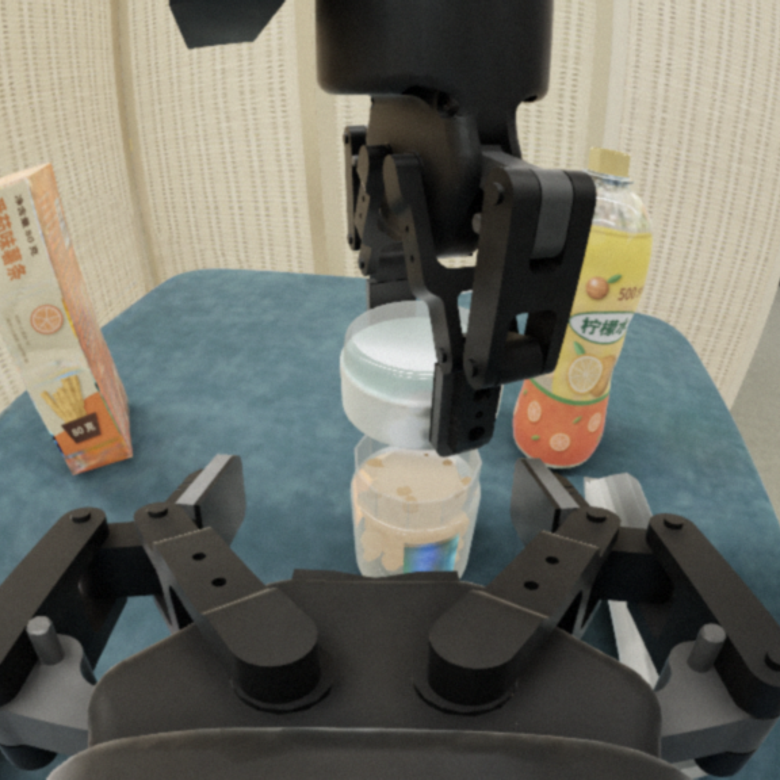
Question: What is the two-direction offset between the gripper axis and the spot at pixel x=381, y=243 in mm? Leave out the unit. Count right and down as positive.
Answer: [+1, -77]

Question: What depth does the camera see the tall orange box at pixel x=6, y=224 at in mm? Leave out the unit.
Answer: 209

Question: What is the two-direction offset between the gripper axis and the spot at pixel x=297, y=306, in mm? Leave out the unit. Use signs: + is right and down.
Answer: [-99, -28]

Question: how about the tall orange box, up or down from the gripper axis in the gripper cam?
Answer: up

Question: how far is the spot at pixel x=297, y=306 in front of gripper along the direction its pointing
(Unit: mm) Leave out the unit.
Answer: 422

